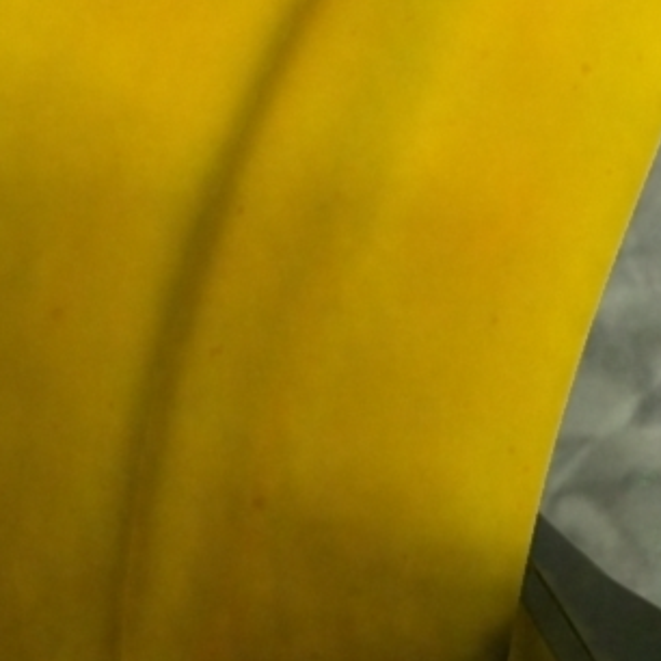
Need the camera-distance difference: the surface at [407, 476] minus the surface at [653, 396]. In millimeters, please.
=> -162 millimeters.
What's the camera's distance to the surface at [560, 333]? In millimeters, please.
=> 106 millimeters.
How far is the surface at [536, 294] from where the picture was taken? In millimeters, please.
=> 104 millimeters.
